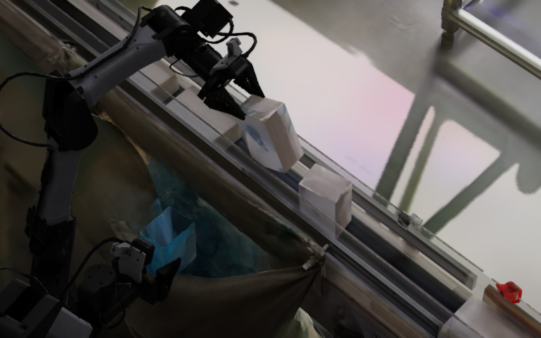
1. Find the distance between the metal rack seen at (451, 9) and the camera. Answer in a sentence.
The metal rack seen at (451, 9) lies at roughly 335 centimeters from the camera.
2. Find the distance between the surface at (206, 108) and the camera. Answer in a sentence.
The surface at (206, 108) lies at roughly 227 centimeters from the camera.
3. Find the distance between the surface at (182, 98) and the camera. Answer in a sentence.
The surface at (182, 98) lies at roughly 228 centimeters from the camera.
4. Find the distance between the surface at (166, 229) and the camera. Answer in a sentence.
The surface at (166, 229) lies at roughly 212 centimeters from the camera.
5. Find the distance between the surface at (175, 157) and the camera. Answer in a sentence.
The surface at (175, 157) lies at roughly 221 centimeters from the camera.
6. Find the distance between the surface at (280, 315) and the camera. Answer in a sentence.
The surface at (280, 315) lies at roughly 213 centimeters from the camera.
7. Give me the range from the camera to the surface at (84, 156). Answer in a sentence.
In this image, the depth of the surface at (84, 156) is roughly 230 centimeters.
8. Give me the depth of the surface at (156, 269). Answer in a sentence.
Judging by eye, the surface at (156, 269) is 207 centimeters from the camera.
